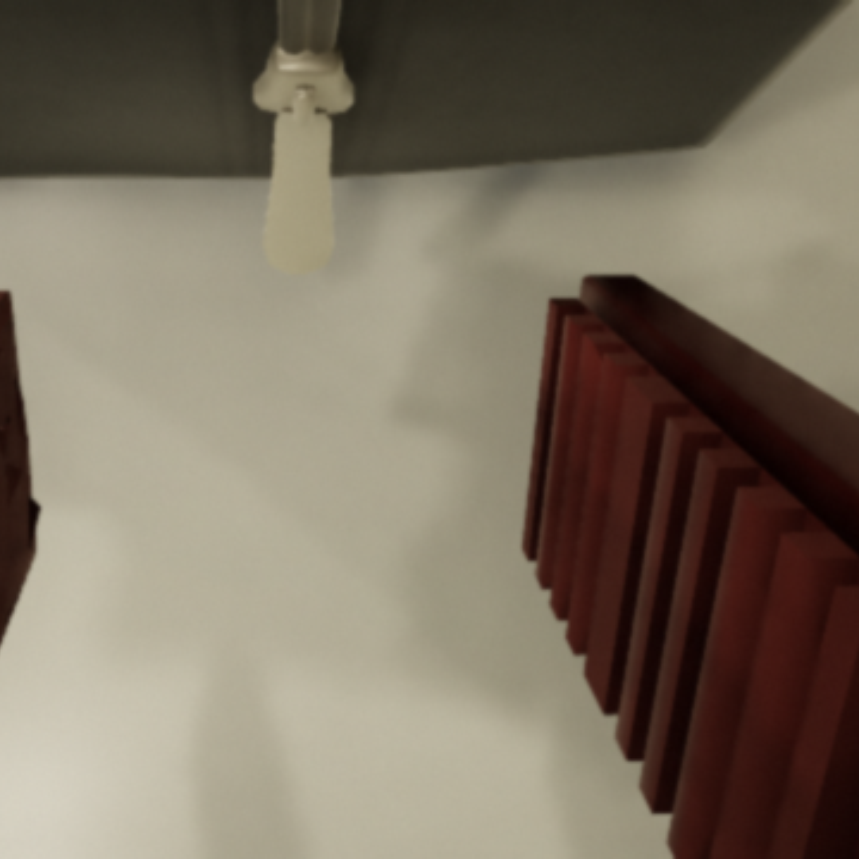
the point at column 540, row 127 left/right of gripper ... right
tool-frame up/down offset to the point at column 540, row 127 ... 0.015 metres up
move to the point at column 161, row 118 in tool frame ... 0.012 metres left, 0.017 metres up, 0.046 metres forward
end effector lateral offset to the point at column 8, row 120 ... 0.030 metres left
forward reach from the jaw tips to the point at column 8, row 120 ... 0.050 metres
